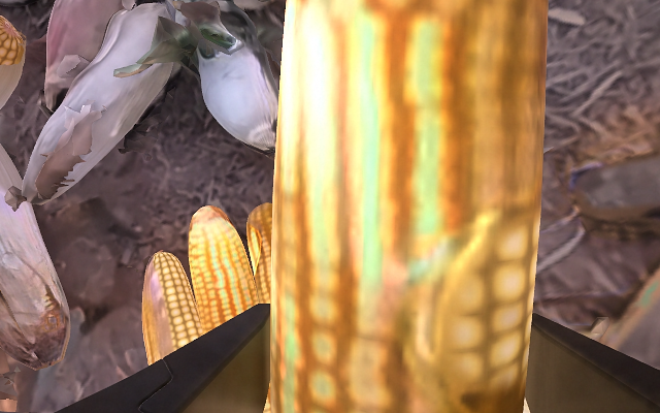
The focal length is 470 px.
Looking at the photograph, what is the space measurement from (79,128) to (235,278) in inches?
7.56

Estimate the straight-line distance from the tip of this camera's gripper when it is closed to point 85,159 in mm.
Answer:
414

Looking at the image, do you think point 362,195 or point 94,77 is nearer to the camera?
point 362,195

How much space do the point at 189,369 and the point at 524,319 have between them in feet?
0.18

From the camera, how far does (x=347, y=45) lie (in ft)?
0.24

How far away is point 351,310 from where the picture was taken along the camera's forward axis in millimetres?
77

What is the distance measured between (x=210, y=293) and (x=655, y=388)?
34.8 cm

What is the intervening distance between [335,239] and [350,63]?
2.8 cm

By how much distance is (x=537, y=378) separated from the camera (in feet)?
0.30

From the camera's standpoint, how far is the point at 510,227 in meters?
0.07

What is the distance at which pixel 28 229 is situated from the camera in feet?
1.51

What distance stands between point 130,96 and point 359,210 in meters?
0.41

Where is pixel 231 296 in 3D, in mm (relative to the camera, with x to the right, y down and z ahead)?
(-80, 73, 380)

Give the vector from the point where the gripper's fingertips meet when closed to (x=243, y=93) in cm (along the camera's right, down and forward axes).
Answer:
(-8.1, -11.8, 26.4)

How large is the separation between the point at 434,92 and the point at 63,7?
1.478 ft

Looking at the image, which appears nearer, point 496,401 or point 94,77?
point 496,401

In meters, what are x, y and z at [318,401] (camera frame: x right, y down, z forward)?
(-0.002, 0.034, 0.083)

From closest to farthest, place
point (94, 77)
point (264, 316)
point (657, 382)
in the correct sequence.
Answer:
point (657, 382) → point (264, 316) → point (94, 77)

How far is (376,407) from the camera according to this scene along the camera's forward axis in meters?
0.08

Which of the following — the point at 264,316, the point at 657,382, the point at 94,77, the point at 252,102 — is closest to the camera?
the point at 657,382

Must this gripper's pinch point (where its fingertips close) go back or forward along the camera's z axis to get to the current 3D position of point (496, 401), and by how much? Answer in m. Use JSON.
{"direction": "back", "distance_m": 0.029}

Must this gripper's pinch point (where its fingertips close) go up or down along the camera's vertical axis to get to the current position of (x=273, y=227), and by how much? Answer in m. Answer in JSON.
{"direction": "up", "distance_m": 0.024}

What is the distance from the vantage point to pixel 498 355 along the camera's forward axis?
0.08m

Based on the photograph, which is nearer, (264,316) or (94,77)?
(264,316)

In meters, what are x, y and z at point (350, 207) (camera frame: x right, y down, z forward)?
(0.003, 0.000, 0.075)

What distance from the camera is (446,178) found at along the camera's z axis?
7.2 cm

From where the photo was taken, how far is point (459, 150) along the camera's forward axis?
0.234 ft
